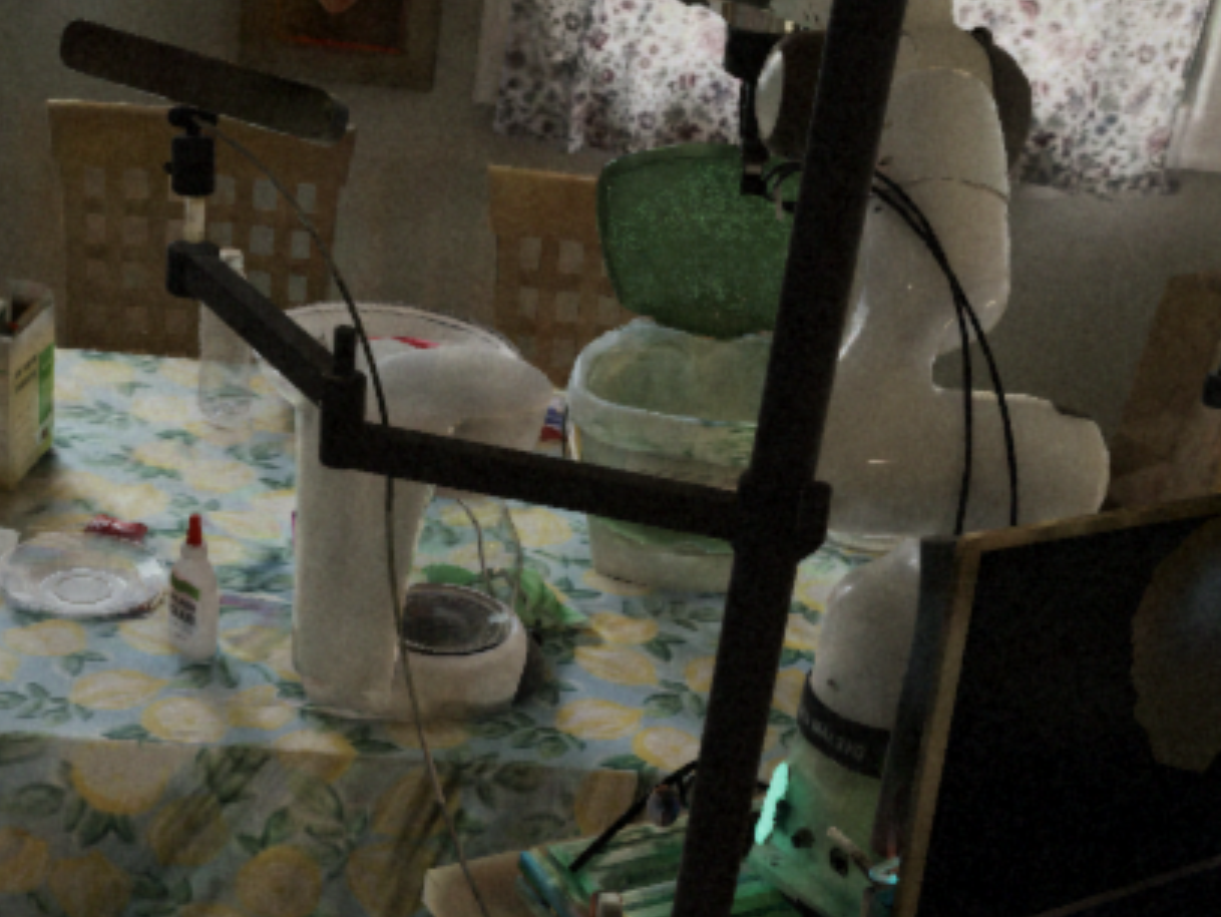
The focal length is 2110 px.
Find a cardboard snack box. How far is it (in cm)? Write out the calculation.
Pixel: (13, 332)
Edge pixels: (9, 277), (9, 490)
Span in the image = 490 - 277 = 213 px
Actual span ≈ 23.6 cm
Distance from the camera = focal length * actual span / span in the image = 2110 * 23.6 / 213 = 233.8 cm
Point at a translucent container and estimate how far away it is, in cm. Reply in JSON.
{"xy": [630, 398], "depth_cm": 230.2}
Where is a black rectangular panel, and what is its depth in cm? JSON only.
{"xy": [1093, 765], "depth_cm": 122.6}
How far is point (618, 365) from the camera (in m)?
2.266
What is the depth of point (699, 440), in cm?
213.6
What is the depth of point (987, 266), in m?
1.508
